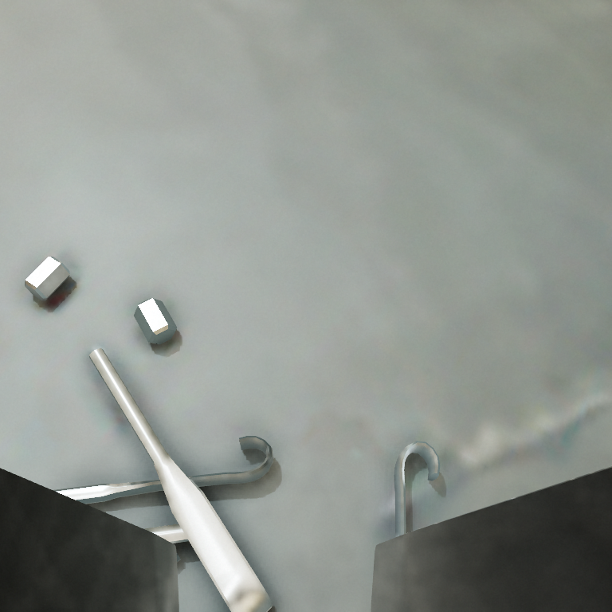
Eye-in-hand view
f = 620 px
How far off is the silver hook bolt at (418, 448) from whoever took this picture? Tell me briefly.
Roughly 8 in.

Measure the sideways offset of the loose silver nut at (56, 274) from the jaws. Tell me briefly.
It's 3 in to the left.

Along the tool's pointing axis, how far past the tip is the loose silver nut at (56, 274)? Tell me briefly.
I'd say 6 in.

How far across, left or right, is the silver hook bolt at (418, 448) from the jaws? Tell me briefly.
2 in to the right to line up with the silver hook bolt at (418, 448).

